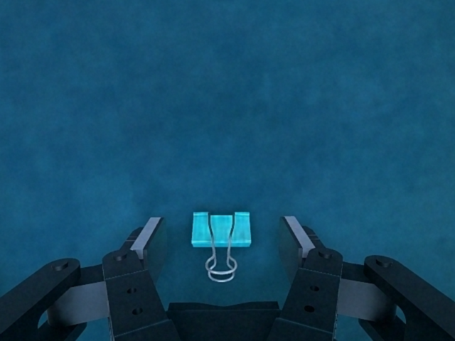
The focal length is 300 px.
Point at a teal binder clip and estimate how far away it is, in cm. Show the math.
Location: (232, 226)
Edges: (221, 215), (221, 282)
Size in pixels = 282 − 215 = 67 px
True size ≈ 3.8 cm
Depth = focal length × true size / size in pixels = 300 × 3.8 / 67 = 17.0 cm
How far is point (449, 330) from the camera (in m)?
0.073
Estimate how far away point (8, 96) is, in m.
0.173
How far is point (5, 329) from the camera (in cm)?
7.3
